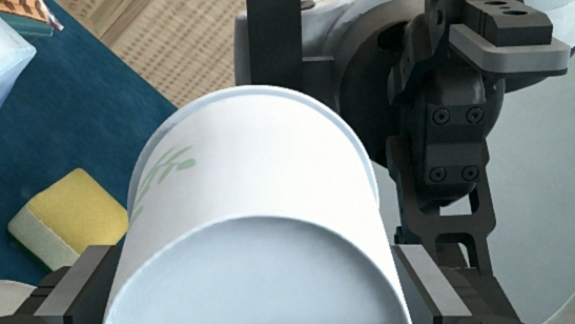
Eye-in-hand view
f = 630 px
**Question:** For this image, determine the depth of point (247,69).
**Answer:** 328 mm, roughly.

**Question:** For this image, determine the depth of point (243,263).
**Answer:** 104 mm, roughly.

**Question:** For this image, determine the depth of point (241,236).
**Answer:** 103 mm, roughly.

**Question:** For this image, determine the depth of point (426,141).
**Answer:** 238 mm, roughly.

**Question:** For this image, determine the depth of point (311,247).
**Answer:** 104 mm, roughly.

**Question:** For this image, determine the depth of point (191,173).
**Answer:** 125 mm, roughly.

